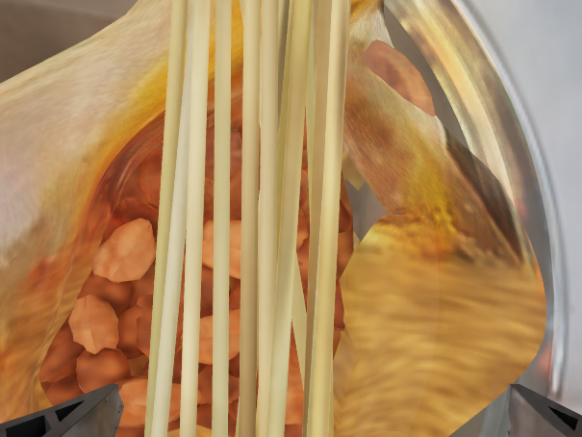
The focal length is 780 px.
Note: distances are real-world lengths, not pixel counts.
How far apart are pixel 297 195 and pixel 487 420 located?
20.3cm

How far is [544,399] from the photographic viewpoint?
4.30 inches

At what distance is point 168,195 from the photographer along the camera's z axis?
5.55 inches

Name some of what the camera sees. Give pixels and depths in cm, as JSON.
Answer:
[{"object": "meat skewers", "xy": [304, 47], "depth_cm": 12.8}]

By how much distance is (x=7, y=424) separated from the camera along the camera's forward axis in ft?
0.32

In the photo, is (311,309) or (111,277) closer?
(311,309)

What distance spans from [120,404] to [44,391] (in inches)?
8.70

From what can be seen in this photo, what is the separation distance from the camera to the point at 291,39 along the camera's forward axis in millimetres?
134

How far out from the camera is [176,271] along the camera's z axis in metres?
0.14

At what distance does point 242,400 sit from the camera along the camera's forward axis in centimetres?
13.1

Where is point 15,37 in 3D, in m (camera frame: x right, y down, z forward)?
(-0.116, -0.076, 0.334)

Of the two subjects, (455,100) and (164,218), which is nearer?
(164,218)

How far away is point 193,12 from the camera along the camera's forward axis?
0.14 meters

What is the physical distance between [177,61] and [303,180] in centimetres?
18.5

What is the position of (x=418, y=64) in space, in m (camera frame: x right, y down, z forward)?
(0.050, -0.061, 0.309)

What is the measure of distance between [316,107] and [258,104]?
11mm

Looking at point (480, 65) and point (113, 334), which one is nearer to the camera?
point (480, 65)

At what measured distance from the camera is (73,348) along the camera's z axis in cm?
31.8
